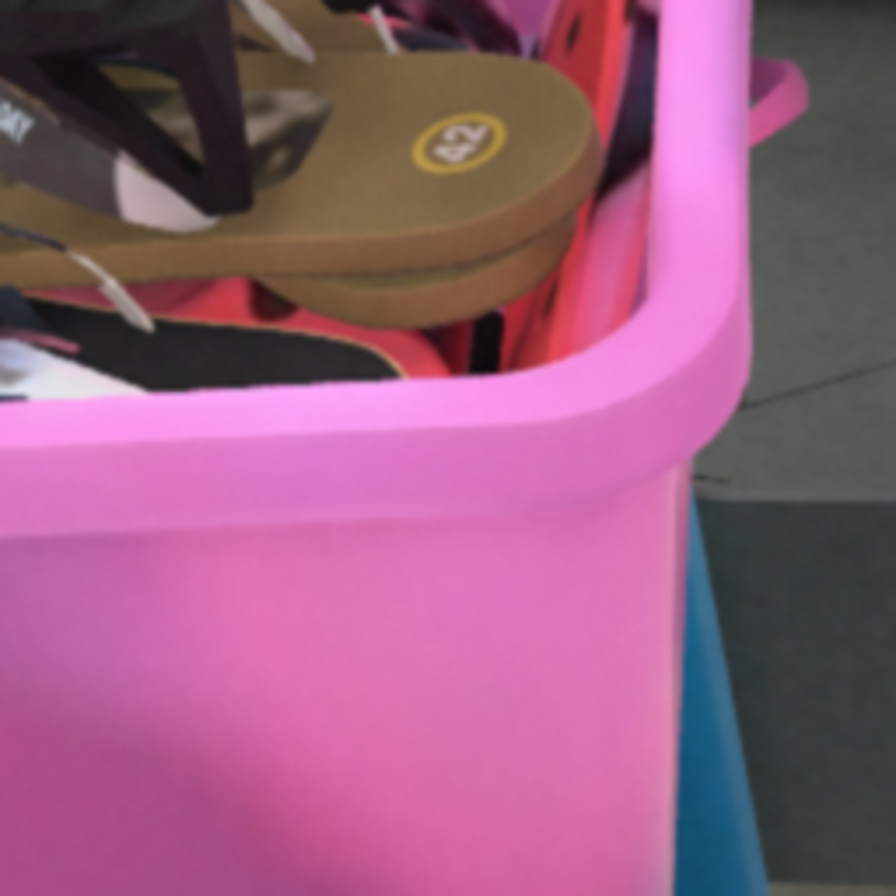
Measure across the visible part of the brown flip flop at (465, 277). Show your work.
True size ≈ 6.9 cm
Edge pixels: (305, 310), (563, 257)
Apparent size = √((563 - 305)² + (310 - 257)²) = 263 px
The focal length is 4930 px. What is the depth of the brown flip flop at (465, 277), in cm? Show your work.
Depth = focal length · true size / apparent size = 4930 · 6.9 / 263 = 129.3 cm
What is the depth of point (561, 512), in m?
1.009
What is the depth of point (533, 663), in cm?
104.0
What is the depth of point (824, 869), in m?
1.745
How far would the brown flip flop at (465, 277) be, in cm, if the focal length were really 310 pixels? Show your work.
Depth = focal length · true size / apparent size = 310 · 6.9 / 263 = 8.1 cm
